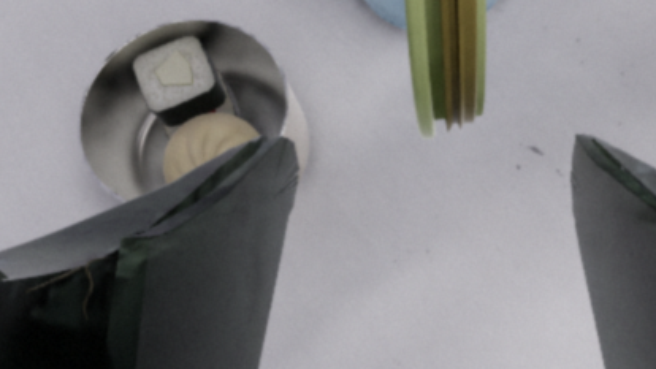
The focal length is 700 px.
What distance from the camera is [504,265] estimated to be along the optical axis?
409mm

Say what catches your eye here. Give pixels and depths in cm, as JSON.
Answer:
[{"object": "sushi roll", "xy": [171, 89], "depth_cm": 41.2}]

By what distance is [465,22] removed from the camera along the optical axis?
5.64 inches

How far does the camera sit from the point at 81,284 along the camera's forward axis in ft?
0.258

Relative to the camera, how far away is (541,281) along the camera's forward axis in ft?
1.320

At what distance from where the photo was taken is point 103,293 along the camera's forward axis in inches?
3.30

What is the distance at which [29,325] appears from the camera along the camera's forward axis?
70mm

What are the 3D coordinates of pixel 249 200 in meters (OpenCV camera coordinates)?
(-0.012, 0.002, 0.125)

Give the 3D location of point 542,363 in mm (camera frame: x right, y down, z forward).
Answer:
(123, 100, 389)

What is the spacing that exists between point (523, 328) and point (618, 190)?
1.011ft

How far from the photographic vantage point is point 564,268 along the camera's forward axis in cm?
40.2

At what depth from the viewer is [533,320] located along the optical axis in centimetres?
39.7
